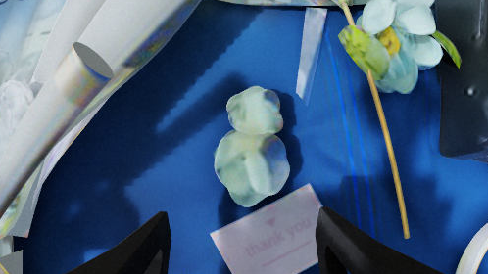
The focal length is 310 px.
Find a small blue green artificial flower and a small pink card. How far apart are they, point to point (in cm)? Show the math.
Small blue green artificial flower: pixel (245, 174), depth: about 13.5 cm
Small pink card: pixel (271, 259), depth: about 14.7 cm
Gap in the image plane: about 4.8 cm
Depth gap = 14.7 - 13.5 = 1.2 cm
Straight-line distance = sqrt(gap in the image plane^2 + depth gap^2) = sqrt(4.8^2 + 1.2^2) = 4.9 cm
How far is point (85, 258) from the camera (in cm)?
14.9
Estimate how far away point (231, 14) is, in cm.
18.0
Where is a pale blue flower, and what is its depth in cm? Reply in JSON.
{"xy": [383, 23], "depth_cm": 14.1}
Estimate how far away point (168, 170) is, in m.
0.160
